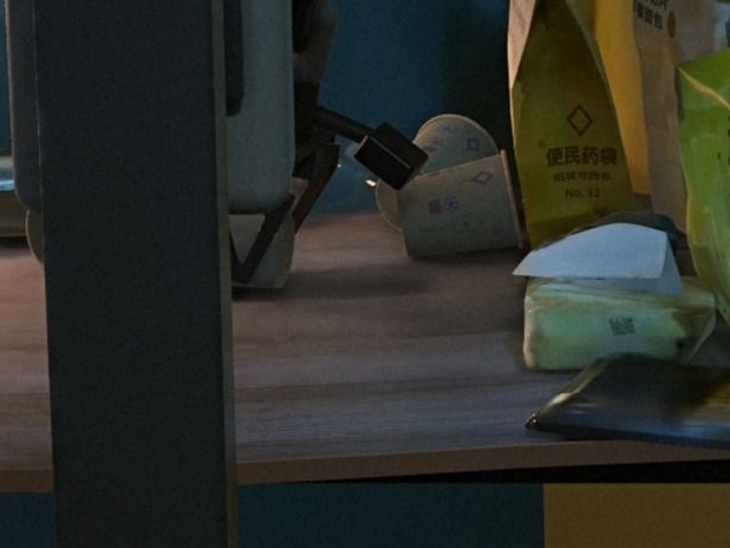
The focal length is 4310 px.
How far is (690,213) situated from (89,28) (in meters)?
0.567

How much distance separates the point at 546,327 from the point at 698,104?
177 mm

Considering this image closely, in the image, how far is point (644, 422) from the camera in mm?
2696

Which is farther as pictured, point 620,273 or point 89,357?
point 620,273

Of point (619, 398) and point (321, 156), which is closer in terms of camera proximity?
point (619, 398)

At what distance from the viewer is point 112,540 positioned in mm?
2531

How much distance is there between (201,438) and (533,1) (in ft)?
2.029

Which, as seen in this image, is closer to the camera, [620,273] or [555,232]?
[620,273]

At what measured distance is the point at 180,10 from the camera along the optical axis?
243.9 cm

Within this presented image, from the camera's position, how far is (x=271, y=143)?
2.603 metres

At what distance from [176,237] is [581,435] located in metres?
0.347

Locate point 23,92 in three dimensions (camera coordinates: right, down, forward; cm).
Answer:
(-20.6, -10.9, 259.9)

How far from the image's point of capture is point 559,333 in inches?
111.41

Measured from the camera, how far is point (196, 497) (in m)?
2.522

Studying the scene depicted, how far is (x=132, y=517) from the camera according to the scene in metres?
2.527

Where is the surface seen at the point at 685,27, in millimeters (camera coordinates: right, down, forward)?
(228, -175, 3069)

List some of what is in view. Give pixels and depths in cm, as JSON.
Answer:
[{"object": "yellow paper bag", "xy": [562, 128], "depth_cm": 304.8}, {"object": "pale green tissue pack", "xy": [597, 284], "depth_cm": 287.8}, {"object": "patterned paper cup", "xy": [471, 221], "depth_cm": 309.0}]

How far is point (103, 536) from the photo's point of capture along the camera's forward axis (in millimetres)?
2531
